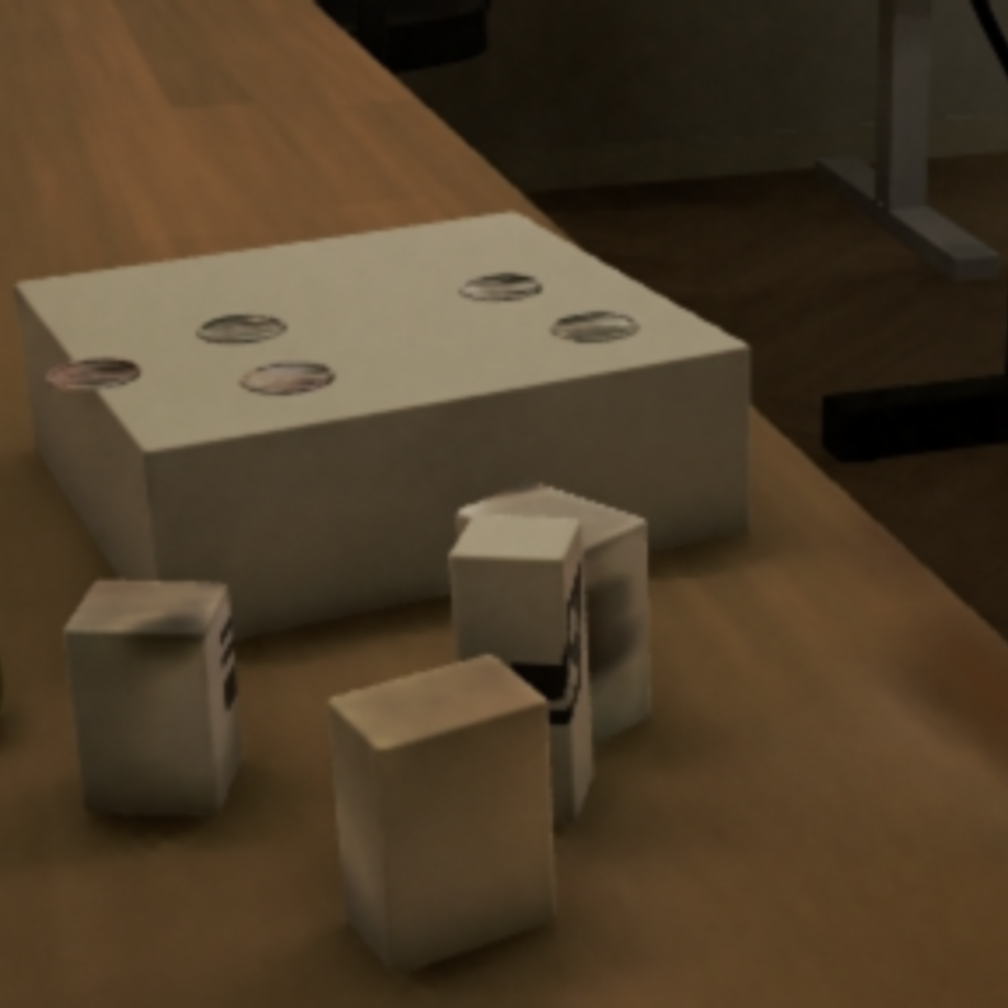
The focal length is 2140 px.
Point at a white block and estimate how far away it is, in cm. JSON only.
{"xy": [481, 866], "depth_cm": 40.9}
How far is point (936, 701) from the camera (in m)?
0.505
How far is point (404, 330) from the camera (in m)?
0.599
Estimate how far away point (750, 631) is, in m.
0.541
